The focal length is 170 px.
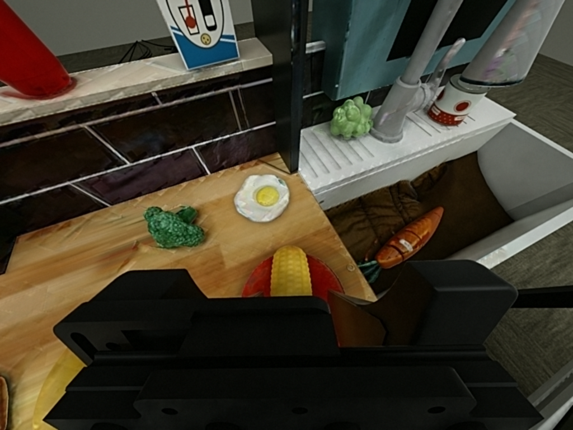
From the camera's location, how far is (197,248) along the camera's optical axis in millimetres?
193

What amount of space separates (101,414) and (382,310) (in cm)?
7.4

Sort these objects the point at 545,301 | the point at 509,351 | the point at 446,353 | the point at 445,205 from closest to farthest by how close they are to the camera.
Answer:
the point at 446,353
the point at 445,205
the point at 545,301
the point at 509,351

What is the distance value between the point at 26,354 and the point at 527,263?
4.438 ft

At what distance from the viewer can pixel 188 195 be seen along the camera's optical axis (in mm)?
227

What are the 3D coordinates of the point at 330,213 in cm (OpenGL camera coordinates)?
(7.5, 0.2, -29.8)

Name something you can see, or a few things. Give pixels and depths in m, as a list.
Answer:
- yellow corn (283, 265): 0.147 m
- toy fried egg (257, 204): 0.212 m
- orange carrot (393, 252): 0.274 m
- gray faucet (395, 99): 0.229 m

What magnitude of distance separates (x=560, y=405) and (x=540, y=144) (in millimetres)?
361

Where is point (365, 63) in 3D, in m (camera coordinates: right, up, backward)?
(0.092, 0.176, -0.202)

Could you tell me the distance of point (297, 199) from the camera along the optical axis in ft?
0.726

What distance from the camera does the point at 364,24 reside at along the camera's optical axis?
168 mm

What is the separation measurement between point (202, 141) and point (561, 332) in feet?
4.067

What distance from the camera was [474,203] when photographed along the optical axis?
0.345 m

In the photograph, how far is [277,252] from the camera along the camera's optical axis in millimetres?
157

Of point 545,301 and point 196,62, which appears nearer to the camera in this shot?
point 196,62

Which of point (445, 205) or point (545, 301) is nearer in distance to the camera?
point (445, 205)

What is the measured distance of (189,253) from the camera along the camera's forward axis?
0.190 m

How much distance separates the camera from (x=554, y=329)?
612 mm
